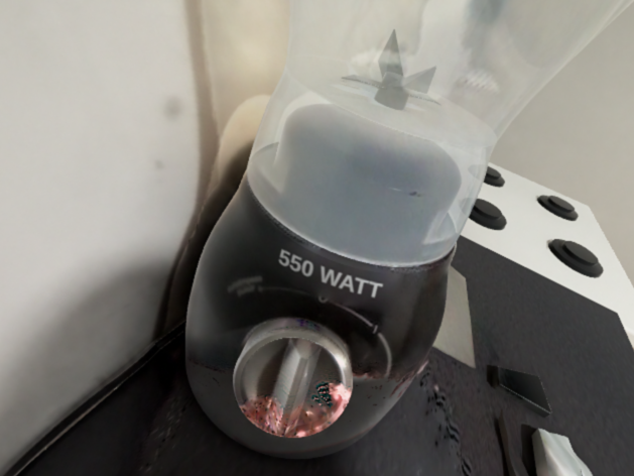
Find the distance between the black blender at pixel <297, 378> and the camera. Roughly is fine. Approximately 12 cm
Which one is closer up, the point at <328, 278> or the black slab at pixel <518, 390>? The point at <328, 278>
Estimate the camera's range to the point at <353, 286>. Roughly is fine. Approximately 13 cm
